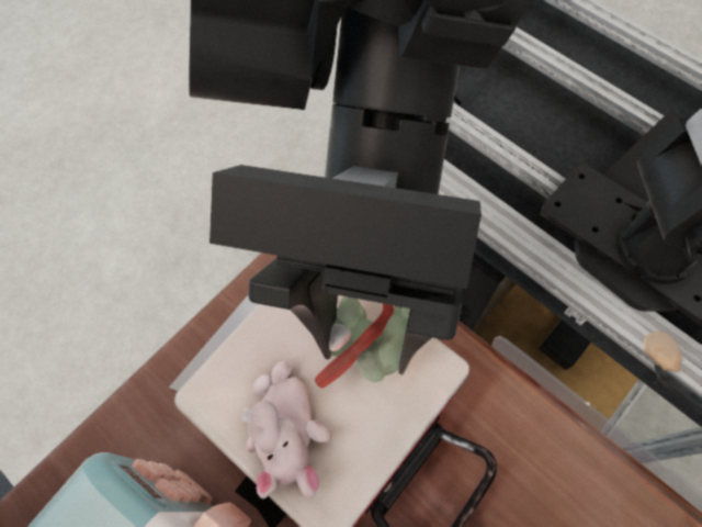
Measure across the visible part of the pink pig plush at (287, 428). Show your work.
Actual size ≈ 7.4 cm
Endpoints: (277, 363), (295, 480)
Size in the image = √((295 − 277)² + (480 − 363)²) = 118 px
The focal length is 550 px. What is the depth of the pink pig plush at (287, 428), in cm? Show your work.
Distance = focal length × actual size / size in the image = 550 × 7.4 / 118 = 34.5 cm
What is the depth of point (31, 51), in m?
1.539
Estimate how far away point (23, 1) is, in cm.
161.9
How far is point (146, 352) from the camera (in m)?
1.178
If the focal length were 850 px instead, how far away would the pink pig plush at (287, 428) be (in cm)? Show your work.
Distance = focal length × actual size / size in the image = 850 × 7.4 / 118 = 53.3 cm
